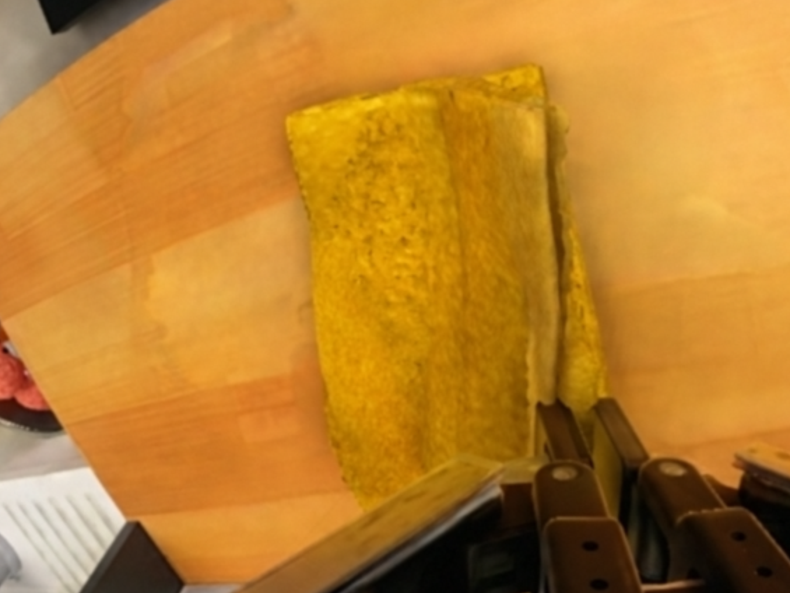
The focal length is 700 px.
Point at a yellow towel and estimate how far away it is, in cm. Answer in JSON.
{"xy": [448, 329], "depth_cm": 20.9}
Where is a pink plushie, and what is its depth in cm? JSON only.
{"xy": [2, 382], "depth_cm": 34.2}
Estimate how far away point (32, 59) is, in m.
0.789
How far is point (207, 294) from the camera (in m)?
0.243
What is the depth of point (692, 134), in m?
0.180
